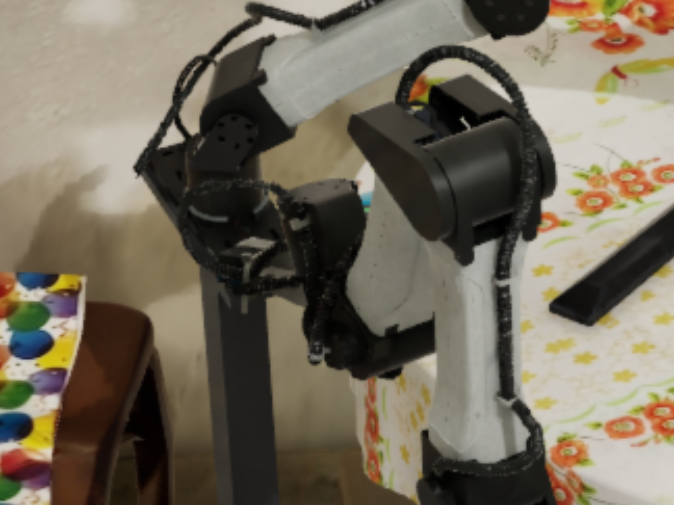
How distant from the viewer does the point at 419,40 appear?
3.151 metres

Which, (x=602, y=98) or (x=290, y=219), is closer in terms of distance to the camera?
(x=290, y=219)

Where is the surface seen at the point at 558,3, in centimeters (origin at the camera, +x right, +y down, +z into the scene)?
(19.6, -22.1, 355.3)

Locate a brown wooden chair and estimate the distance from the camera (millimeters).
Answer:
[86,447], 3515 millimeters

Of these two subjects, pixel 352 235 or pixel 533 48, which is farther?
pixel 533 48

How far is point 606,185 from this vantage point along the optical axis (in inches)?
131.14

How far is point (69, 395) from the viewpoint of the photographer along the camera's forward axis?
11.728 ft

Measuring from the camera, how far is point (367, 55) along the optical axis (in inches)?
124.67

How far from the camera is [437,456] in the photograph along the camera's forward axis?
9.288 ft

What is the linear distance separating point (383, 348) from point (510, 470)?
0.162m

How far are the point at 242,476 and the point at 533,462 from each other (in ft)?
2.182

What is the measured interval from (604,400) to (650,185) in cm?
28.4

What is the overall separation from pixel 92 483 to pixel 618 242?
53.2cm

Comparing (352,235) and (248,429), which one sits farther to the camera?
(248,429)

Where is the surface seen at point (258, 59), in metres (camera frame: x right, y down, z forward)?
(-0.063, -0.155, 3.214)

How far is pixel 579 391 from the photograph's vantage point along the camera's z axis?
3116 millimetres

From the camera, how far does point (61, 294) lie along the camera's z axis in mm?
3641

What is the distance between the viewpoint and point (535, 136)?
2685mm
